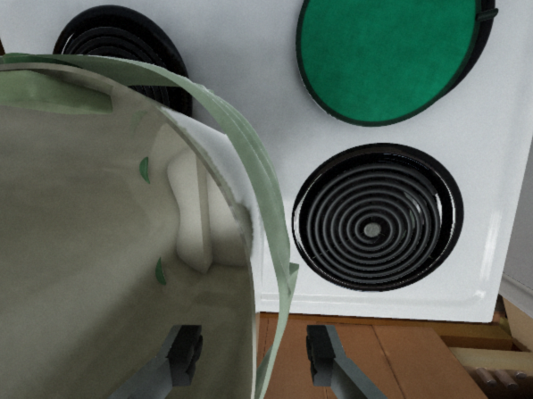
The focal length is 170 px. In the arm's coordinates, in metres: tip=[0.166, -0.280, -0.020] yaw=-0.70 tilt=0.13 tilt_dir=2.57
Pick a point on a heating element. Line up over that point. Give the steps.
Heating element: pixel (369, 231)
Spot straight below the gripper: (258, 310)
Error right in the picture ≈ 0.139 m
Error up in the picture ≈ -0.022 m (as if seen from straight overhead; perspective puts the point's pixel above the landing spot)
Picture right, in the arm's axes = (cos(yaw), sin(yaw)) = (cos(-0.70), sin(-0.70)) = (0.765, -0.644)
Picture up, in the arm's axes = (-sin(yaw), cos(yaw)) = (0.644, 0.765)
Move = error right × picture right + error up × picture up = 0.139 × (0.765, -0.644) + (-0.022) × (0.644, 0.765) = (0.092, -0.106) m
Target = tip + move = (0.166, -0.280) + (0.092, -0.106) = (0.258, -0.386) m
Distance to move = √(0.092² + (-0.106)²) = 0.140 m
Lined up already (within 0.02 m)? 0.140 ≥ 0.02, so no
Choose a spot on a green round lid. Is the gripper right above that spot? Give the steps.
Green round lid: pixel (349, 29)
Spot straight below the gripper: (258, 310)
Error right in the picture ≈ 0.079 m
Error up in the picture ≈ 0.234 m
Picture right, in the arm's axes = (cos(yaw), sin(yaw)) = (cos(-0.70), sin(-0.70)) = (0.765, -0.644)
Picture up, in the arm's axes = (-sin(yaw), cos(yaw)) = (0.644, 0.765)
Move = error right × picture right + error up × picture up = 0.079 × (0.765, -0.644) + 0.234 × (0.644, 0.765) = (0.211, 0.128) m
Target = tip + move = (0.166, -0.280) + (0.211, 0.128) = (0.377, -0.152) m
Distance to move = √(0.211² + 0.128²) = 0.247 m
Lined up (within 0.02 m)? 0.247 ≥ 0.02, so no
